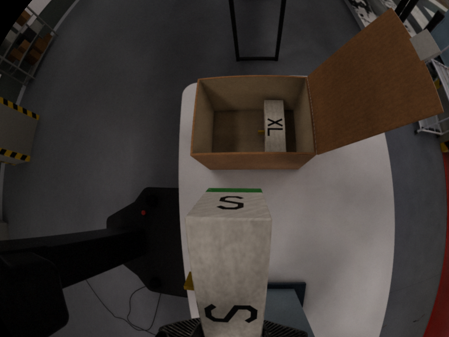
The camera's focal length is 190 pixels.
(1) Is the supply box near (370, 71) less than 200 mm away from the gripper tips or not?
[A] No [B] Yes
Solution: [A] No
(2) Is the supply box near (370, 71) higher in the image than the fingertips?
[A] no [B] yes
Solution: [B] yes
